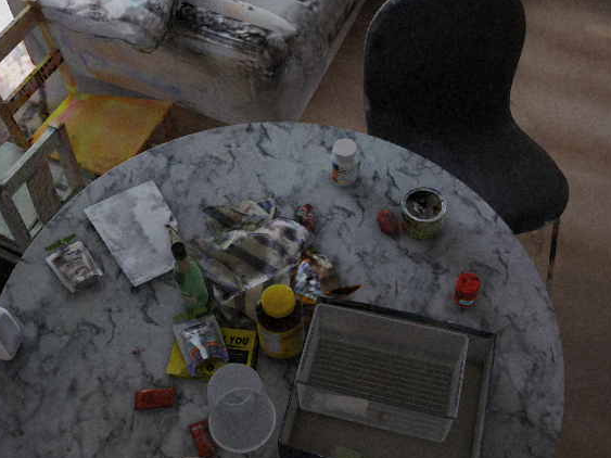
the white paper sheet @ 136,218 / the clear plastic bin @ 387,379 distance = 0.59 metres.
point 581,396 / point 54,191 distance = 1.53 metres.
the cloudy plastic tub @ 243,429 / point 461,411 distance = 0.38 metres.
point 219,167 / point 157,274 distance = 0.28 metres.
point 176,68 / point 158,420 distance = 1.37 metres.
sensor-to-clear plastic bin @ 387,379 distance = 1.39 metres.
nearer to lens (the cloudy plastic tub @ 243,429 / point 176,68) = The cloudy plastic tub @ 243,429.
